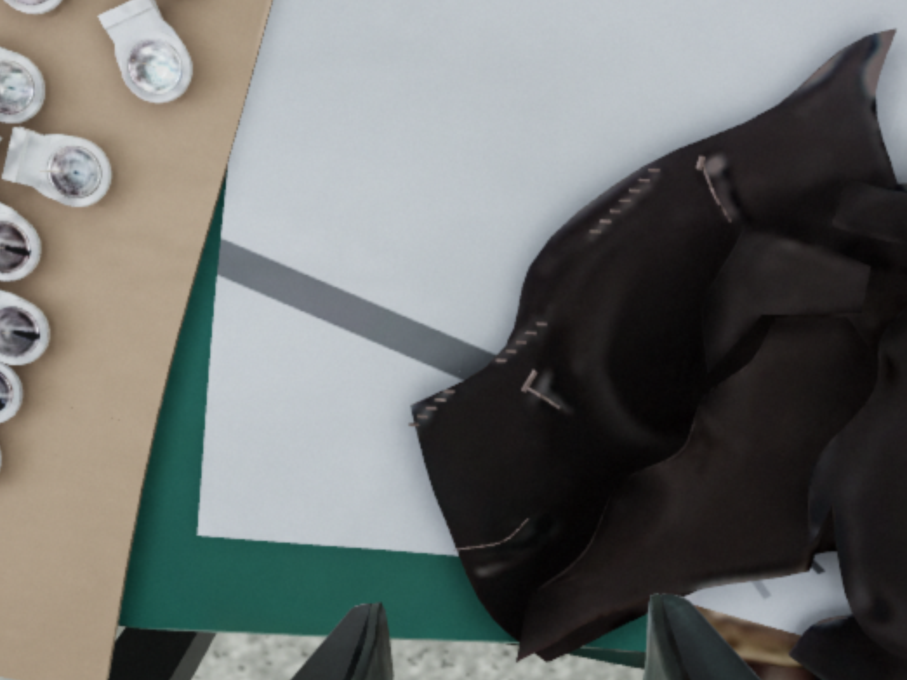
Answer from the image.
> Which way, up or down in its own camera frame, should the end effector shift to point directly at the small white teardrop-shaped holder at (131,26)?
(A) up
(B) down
A
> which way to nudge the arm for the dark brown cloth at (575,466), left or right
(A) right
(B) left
A
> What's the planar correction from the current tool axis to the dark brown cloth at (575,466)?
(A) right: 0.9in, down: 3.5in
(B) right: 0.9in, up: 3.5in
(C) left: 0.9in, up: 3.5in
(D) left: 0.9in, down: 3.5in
A
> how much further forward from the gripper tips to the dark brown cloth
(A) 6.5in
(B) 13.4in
A
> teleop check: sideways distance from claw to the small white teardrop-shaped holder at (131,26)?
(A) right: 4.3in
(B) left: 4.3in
B
